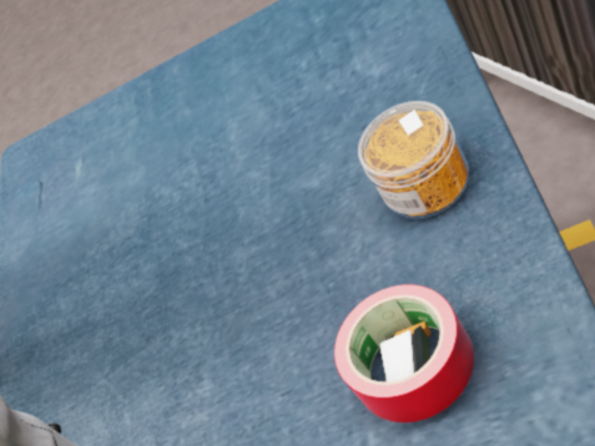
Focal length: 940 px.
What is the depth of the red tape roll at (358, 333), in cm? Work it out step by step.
True span ≈ 11.0 cm
Edge pixels: (364, 299), (446, 408)
Span in pixels = √((446 − 364)² + (408 − 299)²) = 136 px
Depth = focal length × true span / span in pixels = 940 × 11.0 / 136 = 76.0 cm
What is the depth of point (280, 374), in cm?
82.4
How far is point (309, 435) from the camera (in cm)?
77.6
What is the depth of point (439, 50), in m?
0.942
